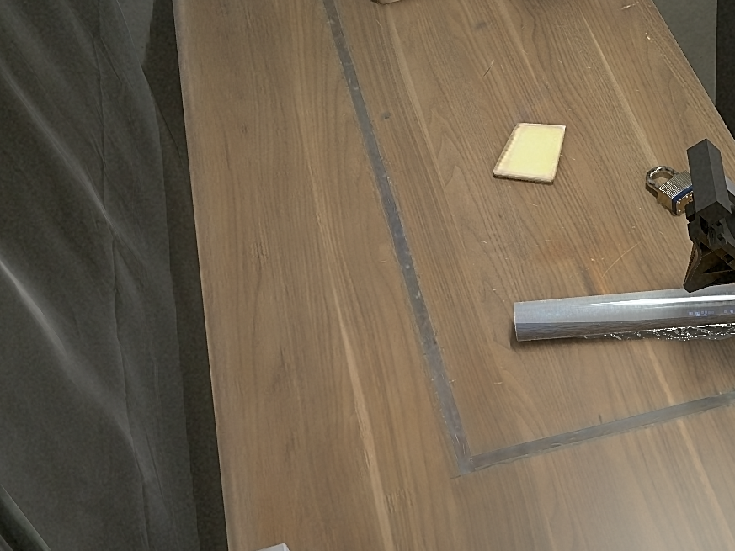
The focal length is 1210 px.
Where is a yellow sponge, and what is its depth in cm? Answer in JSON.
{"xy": [522, 160], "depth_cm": 163.5}
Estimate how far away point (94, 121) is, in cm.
171.6
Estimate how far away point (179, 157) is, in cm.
252.5
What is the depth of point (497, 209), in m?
1.60
